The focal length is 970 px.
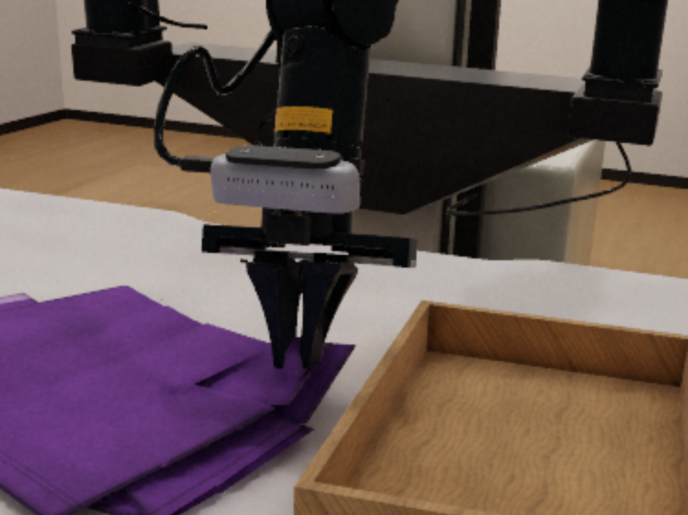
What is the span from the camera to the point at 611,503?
1.807 feet

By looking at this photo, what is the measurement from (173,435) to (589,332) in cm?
31.7

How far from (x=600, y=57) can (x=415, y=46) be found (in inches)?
13.12

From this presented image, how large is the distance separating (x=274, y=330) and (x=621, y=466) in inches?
9.41

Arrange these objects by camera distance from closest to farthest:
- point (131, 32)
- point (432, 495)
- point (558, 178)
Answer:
point (432, 495)
point (131, 32)
point (558, 178)

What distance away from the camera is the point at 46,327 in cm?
77.1

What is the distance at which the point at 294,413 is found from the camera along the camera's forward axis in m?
0.63

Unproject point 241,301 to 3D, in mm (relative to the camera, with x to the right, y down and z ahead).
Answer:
(-90, 39, 863)

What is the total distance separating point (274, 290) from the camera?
63.5 cm

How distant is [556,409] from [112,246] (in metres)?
0.52

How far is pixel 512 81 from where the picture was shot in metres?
1.18

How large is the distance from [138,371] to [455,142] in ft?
2.06

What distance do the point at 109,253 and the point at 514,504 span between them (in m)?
0.56

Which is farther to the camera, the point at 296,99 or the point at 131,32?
the point at 131,32

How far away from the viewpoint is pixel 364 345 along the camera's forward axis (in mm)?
777

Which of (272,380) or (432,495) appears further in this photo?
(272,380)

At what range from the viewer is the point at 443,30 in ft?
4.23

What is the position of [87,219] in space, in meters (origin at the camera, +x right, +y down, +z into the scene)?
(-0.280, -0.041, 1.092)

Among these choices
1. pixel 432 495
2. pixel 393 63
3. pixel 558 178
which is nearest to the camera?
pixel 432 495

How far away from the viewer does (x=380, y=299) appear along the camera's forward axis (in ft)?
2.88

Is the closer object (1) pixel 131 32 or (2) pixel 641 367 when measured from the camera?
(2) pixel 641 367

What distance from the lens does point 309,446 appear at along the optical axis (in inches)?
24.32

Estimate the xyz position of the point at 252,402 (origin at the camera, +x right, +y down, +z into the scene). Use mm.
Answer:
(-59, 93, 622)
